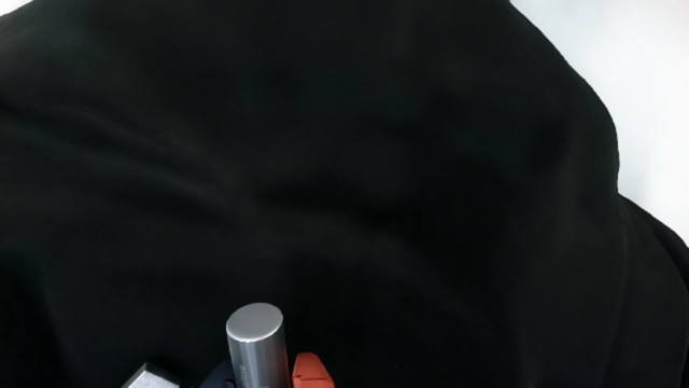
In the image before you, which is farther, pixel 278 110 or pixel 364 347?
pixel 364 347

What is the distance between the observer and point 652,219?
0.446 feet

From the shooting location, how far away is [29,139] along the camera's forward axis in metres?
0.062

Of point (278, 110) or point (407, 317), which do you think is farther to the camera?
point (407, 317)

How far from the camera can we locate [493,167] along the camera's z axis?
0.087 metres

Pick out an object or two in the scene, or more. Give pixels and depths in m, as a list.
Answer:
- grey battery (250,338): 0.089 m

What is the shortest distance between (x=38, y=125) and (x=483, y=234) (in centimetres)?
9.7

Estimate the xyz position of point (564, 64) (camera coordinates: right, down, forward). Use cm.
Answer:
(5.4, -3.2, 9.3)

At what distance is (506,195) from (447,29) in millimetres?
40

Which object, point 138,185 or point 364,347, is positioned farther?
point 364,347

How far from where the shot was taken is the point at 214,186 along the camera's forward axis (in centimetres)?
9.5

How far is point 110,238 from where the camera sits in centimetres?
10.3

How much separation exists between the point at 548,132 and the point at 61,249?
124 mm

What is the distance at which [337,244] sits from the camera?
0.123 meters

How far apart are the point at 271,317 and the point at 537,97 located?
0.080 meters

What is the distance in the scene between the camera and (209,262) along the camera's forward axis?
0.378 feet

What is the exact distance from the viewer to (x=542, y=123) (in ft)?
0.277

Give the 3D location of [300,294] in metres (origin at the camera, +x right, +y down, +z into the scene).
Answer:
(-0.015, 0.034, 0.130)
